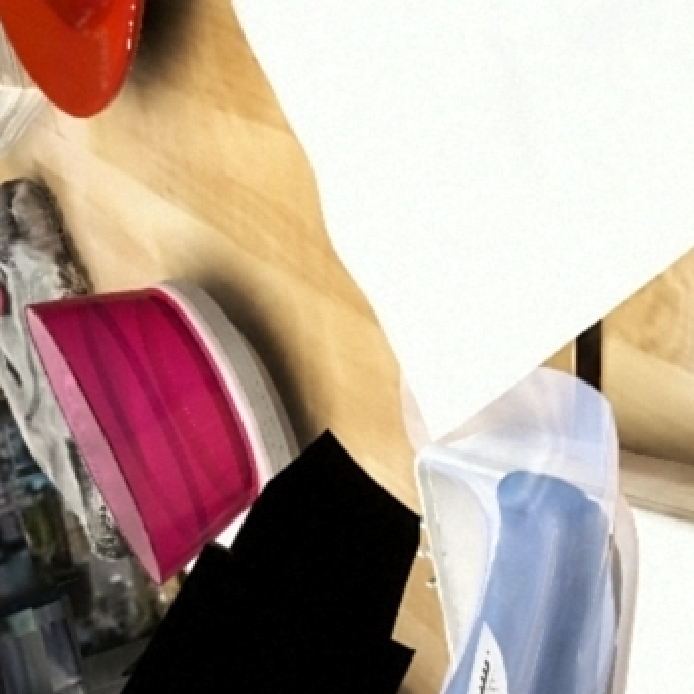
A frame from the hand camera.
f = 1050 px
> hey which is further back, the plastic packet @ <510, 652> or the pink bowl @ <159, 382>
the pink bowl
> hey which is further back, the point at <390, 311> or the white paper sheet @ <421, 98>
the point at <390, 311>
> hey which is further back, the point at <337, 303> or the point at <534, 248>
the point at <337, 303>
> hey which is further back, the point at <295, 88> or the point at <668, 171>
the point at <295, 88>
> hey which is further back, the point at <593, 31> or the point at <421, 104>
the point at <421, 104>
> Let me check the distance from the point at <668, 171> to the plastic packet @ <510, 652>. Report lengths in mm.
117 millimeters
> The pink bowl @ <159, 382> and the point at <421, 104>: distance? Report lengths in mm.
155 millimeters
